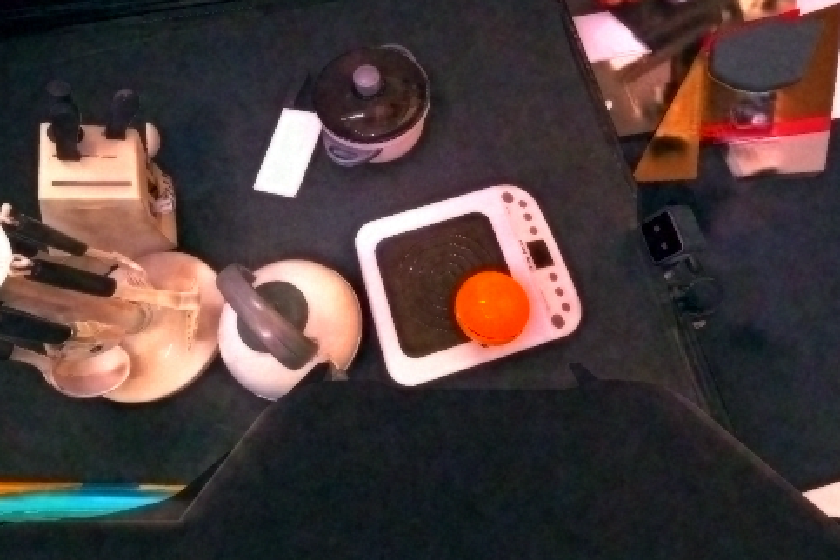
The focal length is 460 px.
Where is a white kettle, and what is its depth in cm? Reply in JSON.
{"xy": [298, 355], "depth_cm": 32.6}
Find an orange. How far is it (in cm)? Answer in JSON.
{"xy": [484, 296], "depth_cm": 35.5}
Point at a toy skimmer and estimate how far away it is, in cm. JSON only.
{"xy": [65, 273], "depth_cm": 28.0}
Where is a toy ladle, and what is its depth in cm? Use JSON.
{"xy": [98, 374], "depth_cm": 39.3}
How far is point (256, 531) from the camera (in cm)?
2.5
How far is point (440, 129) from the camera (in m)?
0.52
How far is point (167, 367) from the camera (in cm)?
41.1
